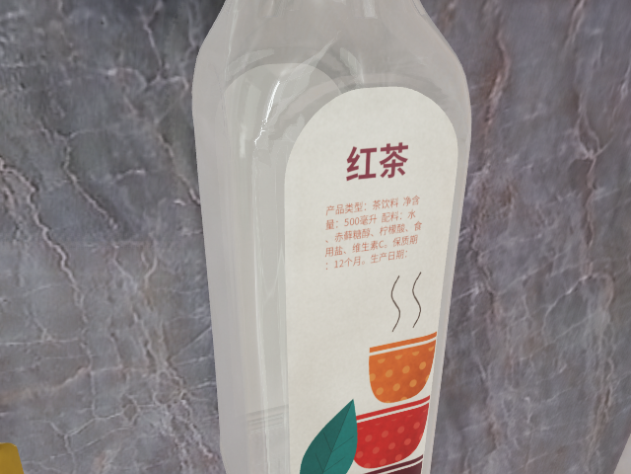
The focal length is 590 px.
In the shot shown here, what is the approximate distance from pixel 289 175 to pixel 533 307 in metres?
0.159

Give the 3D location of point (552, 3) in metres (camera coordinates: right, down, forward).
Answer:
(0.076, -0.075, 0.190)

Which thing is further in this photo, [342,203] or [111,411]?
[111,411]

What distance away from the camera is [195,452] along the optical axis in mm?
209

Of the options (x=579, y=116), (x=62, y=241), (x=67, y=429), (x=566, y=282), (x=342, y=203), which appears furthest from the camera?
(x=566, y=282)

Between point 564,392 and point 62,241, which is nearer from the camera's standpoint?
point 62,241

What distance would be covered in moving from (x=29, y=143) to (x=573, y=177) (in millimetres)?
182

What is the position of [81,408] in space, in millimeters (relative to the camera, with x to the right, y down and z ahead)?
(-74, 54, 187)

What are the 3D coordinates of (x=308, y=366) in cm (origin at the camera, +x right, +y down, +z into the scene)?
(-0.2, 2.9, 13.5)

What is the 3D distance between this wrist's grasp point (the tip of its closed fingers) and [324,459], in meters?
0.052

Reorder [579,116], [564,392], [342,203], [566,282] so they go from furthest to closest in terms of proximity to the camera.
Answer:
[564,392] → [566,282] → [579,116] → [342,203]

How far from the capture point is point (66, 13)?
14.6 centimetres

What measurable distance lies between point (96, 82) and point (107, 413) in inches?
4.10

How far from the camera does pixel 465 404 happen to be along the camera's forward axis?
0.811 feet

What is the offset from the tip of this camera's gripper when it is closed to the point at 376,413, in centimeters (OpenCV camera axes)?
(1.4, 0.8, 4.9)

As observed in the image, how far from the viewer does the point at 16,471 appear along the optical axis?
0.299 ft

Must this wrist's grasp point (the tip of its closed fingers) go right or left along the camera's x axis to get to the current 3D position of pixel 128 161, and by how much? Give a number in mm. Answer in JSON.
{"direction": "left", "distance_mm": 53}

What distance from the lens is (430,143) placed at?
124 millimetres

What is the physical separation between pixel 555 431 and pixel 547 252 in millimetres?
97

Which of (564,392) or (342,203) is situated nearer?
(342,203)

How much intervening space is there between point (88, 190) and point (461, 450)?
189mm

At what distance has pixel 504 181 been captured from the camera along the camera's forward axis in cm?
21.0

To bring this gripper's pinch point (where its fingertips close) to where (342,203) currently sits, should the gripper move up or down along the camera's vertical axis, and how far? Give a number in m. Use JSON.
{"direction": "up", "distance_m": 0.043}

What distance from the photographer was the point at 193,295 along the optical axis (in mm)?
186

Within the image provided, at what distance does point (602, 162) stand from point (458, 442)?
12.9 cm

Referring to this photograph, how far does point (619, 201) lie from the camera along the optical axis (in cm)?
23.4

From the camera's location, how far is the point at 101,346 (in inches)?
7.15
